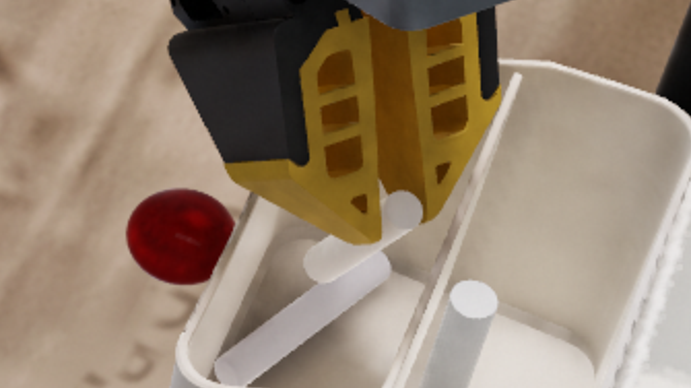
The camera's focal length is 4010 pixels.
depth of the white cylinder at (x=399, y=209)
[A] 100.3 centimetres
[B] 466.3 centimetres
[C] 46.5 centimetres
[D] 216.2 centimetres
[A] 100.3 centimetres
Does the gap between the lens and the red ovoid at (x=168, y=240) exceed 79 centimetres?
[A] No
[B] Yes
[B] Yes
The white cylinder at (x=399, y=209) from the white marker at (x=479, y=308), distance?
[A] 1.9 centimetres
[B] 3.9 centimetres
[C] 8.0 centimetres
[B] 3.9 centimetres
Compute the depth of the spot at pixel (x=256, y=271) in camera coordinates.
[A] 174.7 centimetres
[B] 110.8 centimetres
[B] 110.8 centimetres
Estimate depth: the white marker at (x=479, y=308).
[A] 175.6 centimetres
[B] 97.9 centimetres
[B] 97.9 centimetres
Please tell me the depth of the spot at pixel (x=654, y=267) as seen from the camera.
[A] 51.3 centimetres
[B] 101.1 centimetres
[B] 101.1 centimetres
